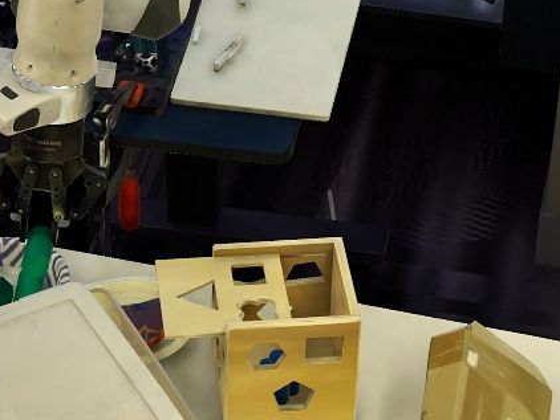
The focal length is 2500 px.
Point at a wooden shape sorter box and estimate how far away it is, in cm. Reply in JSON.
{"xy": [307, 354], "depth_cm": 271.8}
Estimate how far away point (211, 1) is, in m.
3.016
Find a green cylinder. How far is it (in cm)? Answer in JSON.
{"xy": [36, 253], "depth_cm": 266.6}
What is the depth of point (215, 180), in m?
3.930
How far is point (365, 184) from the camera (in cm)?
423.2
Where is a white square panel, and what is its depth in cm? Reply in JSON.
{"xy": [288, 68], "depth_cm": 290.8}
